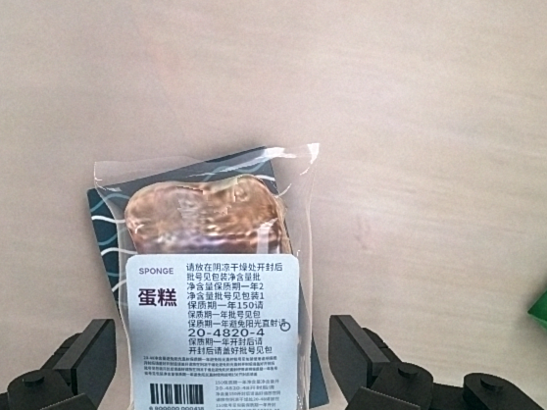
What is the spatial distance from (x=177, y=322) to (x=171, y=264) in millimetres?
23

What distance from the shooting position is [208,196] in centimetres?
15.7

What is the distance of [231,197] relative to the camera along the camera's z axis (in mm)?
156

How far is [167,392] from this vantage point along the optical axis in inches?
5.79

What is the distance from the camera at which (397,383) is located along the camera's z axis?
3.88 inches

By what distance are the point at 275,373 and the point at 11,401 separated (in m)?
0.096

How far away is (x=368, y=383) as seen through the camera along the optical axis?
110 millimetres

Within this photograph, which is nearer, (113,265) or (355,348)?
(355,348)

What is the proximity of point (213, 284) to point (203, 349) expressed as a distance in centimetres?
2.6

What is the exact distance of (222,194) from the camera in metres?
0.157

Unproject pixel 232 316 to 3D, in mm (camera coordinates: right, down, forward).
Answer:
(-16, 44, 146)

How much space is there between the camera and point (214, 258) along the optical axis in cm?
14.4

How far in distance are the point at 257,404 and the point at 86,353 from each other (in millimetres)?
77

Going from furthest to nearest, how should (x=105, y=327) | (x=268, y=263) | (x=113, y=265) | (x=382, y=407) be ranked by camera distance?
(x=113, y=265) > (x=268, y=263) > (x=105, y=327) > (x=382, y=407)

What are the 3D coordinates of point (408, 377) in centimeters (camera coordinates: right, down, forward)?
(3.4, 4.4, 10.1)

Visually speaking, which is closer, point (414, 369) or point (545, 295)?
point (414, 369)

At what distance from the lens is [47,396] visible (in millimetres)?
84

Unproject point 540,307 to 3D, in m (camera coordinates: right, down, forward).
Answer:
(0.152, 0.060, 0.237)

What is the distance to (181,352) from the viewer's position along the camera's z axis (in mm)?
145

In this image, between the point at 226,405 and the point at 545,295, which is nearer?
the point at 226,405

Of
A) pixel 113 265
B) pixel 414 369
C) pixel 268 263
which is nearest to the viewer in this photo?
pixel 414 369

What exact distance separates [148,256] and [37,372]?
0.185 feet

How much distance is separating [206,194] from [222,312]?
0.157ft
